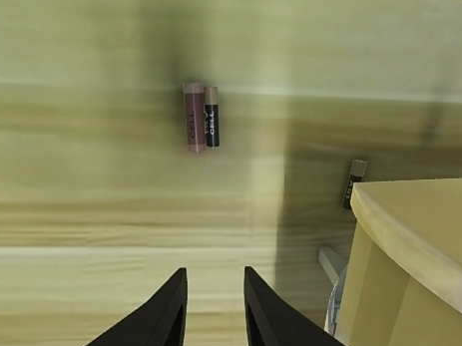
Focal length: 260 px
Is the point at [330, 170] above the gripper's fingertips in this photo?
Yep.
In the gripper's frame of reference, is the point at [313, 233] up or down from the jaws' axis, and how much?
5.5 cm down.
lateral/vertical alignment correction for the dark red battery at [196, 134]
1.5 cm to the left and 4.3 cm up.
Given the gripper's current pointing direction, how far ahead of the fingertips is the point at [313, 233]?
12.1 cm.
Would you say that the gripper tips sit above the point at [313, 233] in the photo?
Nope.
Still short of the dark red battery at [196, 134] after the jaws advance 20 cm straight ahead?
Nope.
